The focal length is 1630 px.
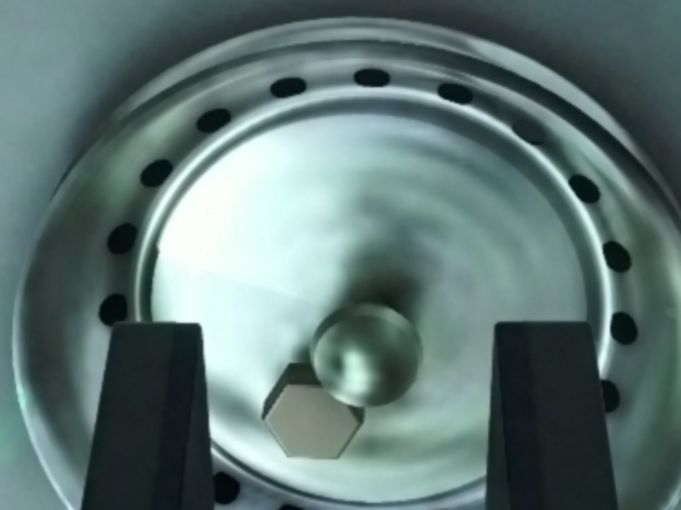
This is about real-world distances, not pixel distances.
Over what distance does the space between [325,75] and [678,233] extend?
4.2cm

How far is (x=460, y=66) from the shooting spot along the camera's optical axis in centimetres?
16.5

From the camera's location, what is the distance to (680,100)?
0.185m

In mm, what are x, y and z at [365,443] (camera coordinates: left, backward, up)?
(-3, -198, -23)

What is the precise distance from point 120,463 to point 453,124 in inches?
3.29

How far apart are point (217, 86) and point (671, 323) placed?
58mm

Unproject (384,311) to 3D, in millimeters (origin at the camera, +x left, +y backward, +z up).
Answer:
(-5, -181, -6)

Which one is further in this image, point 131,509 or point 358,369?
point 358,369

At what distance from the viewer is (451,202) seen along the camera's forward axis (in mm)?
185

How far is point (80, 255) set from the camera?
18.4 centimetres

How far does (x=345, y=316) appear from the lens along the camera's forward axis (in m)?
0.181

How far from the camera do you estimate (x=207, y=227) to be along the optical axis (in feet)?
0.615

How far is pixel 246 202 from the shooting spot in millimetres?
186

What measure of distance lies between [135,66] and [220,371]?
0.124ft

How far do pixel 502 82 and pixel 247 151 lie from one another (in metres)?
0.033

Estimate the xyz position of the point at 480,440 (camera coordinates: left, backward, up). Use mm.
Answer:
(-17, -198, -23)

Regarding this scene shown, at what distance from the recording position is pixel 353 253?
0.188 meters

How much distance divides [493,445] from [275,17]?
0.241 feet

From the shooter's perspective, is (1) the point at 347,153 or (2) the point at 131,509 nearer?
(2) the point at 131,509

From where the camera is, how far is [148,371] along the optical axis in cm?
11.5

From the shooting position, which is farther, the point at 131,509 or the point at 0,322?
the point at 0,322
